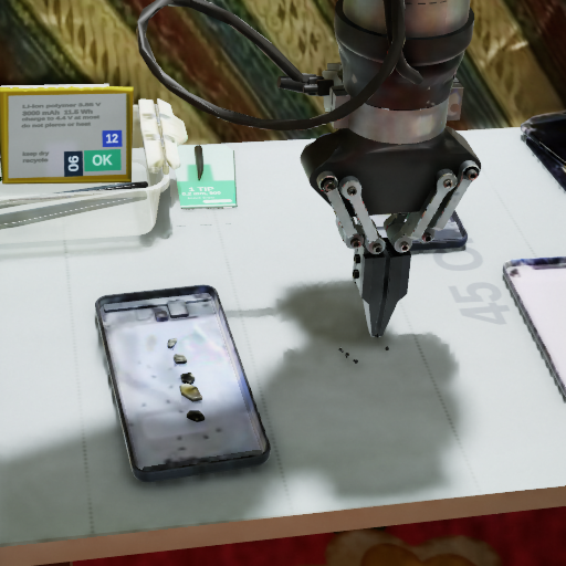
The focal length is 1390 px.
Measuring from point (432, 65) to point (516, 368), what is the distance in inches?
7.86

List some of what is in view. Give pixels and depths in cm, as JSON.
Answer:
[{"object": "phone battery", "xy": [92, 128], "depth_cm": 93.4}]

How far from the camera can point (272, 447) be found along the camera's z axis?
2.377 ft

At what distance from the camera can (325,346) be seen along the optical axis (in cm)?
79.8

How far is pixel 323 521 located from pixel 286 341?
0.141 metres

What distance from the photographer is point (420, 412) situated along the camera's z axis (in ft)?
2.464

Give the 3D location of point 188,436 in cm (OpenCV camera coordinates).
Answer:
(-4.9, 8.0, 72.6)

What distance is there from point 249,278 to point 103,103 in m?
0.176

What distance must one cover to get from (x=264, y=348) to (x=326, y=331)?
0.132 ft

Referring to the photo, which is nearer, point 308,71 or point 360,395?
point 360,395

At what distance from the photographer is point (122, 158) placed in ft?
3.066

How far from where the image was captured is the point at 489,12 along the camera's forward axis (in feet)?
3.216

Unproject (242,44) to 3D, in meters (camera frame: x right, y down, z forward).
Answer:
(-0.028, -0.164, 0.958)

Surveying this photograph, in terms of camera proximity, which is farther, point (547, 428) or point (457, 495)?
point (547, 428)

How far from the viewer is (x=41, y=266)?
2.809 ft

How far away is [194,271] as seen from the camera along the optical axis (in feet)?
2.813

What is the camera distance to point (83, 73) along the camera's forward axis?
948 millimetres

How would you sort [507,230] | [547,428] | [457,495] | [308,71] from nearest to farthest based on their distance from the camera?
[457,495] → [547,428] → [507,230] → [308,71]
